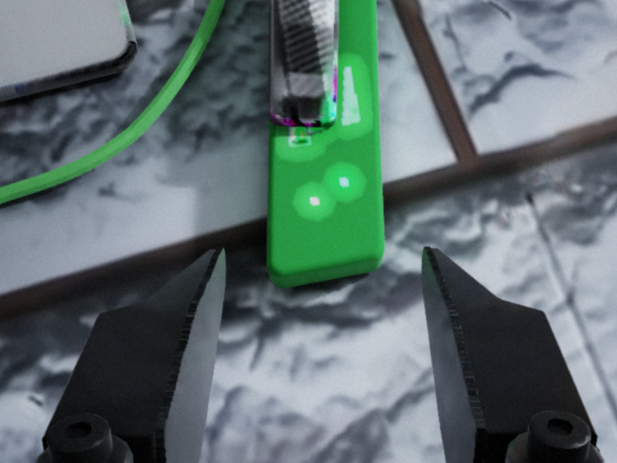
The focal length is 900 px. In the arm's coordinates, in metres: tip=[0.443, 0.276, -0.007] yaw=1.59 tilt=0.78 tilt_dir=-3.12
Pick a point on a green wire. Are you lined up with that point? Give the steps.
Green wire: at (173, 85)
Going straight down, the gripper lands at: (324, 311)
Error right in the picture: about -0.035 m
Error up in the picture: about 0.051 m
Picture right, in the arm's axes = (cos(yaw), sin(yaw)) = (cos(1.59), sin(1.59)) = (-0.019, 1.000)
Picture up, in the arm's axes = (-sin(yaw), cos(yaw)) = (-1.000, -0.019)
Move = error right * picture right + error up * picture up = -0.035 * (-0.019, 1.000) + 0.051 * (-1.000, -0.019) = (-0.050, -0.036) m
New position = tip + move = (0.443, 0.276) + (-0.050, -0.036) = (0.393, 0.240) m
Length of the move = sqrt((-0.050)^2 + (-0.036)^2) = 0.062 m
Lined up (within 0.02 m)? 0.062 >= 0.02, so no
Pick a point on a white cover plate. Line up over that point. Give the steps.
White cover plate: at (84, 25)
Going straight down, the gripper lands at: (324, 311)
Error right in the picture: about -0.056 m
Error up in the picture: about 0.066 m
Picture right, in the arm's axes = (cos(yaw), sin(yaw)) = (cos(1.59), sin(1.59)) = (-0.019, 1.000)
Picture up, in the arm's axes = (-sin(yaw), cos(yaw)) = (-1.000, -0.019)
Move = error right * picture right + error up * picture up = -0.056 * (-0.019, 1.000) + 0.066 * (-1.000, -0.019) = (-0.065, -0.057) m
New position = tip + move = (0.443, 0.276) + (-0.065, -0.057) = (0.378, 0.219) m
Length of the move = sqrt((-0.065)^2 + (-0.057)^2) = 0.086 m
Lined up before the move (within 0.02 m)? 0.086 >= 0.02, so no
